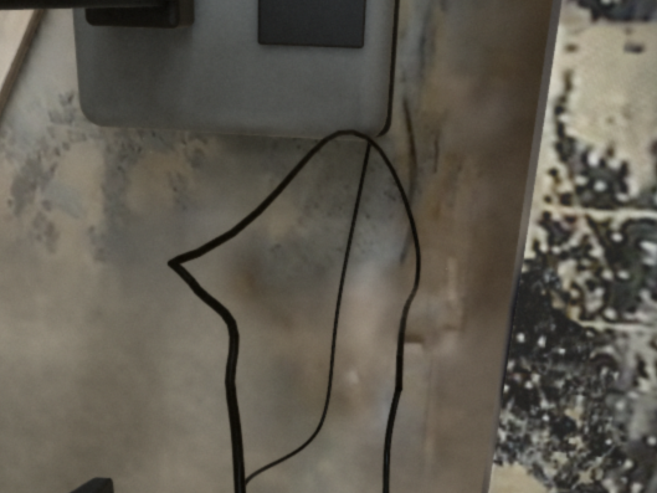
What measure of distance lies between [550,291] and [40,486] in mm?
1513

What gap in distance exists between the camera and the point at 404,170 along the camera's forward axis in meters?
1.209

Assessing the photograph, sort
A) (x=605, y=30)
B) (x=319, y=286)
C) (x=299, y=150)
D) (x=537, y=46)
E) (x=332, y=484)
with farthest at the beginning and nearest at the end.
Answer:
(x=332, y=484), (x=319, y=286), (x=299, y=150), (x=537, y=46), (x=605, y=30)

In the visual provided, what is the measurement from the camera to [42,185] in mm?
1289

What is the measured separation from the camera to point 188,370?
1.391 m

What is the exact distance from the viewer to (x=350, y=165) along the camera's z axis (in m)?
1.216

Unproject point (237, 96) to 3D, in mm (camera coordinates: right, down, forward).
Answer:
(-132, -219, 1004)

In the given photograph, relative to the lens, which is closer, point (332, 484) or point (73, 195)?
point (73, 195)

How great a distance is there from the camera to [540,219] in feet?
0.977

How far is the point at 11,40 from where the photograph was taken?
3.796ft

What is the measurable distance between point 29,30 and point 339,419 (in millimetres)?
917

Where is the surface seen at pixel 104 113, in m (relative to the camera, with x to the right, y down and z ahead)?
(-0.337, -0.200, 1.035)

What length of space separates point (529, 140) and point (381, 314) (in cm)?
40.9

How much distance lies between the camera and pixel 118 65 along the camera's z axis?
1.006 m

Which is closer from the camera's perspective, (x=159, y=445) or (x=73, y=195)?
(x=73, y=195)

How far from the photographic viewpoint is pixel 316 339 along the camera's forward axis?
1.338m

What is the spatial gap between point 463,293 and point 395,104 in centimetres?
36.6
